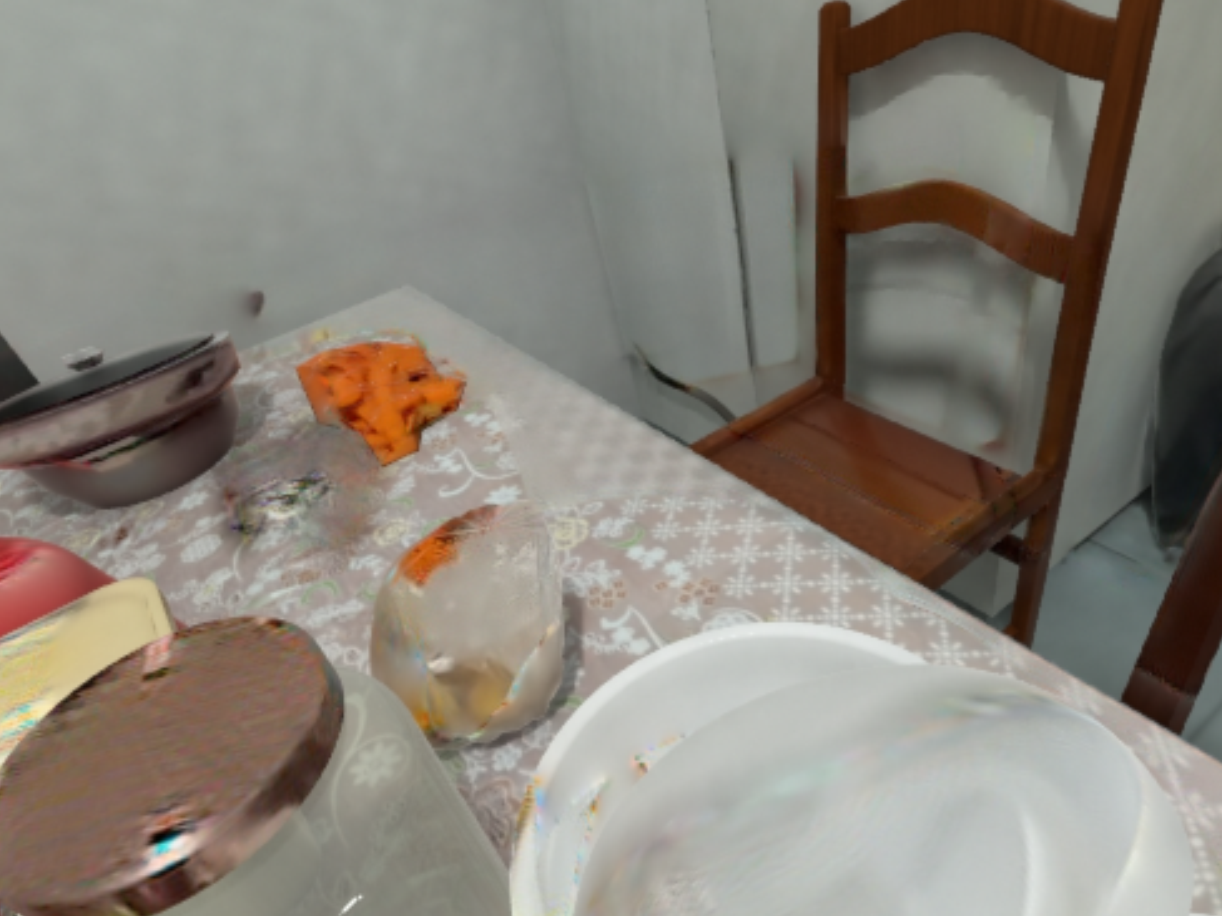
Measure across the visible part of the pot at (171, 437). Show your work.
Physical size ≈ 16.1 cm
Edges: (87, 347), (110, 509)
Apparent size = √((110 − 87)² + (509 − 347)²) = 164 px
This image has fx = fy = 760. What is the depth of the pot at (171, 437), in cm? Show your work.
Distance = focal length × physical size ÷ apparent size = 760 × 16.1 ÷ 164 = 74.6 cm
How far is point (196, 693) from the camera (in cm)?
24.5
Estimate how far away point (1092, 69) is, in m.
0.794
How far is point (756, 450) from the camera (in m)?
1.200
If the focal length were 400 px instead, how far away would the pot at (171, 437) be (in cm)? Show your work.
Distance = focal length × physical size ÷ apparent size = 400 × 16.1 ÷ 164 = 39.3 cm
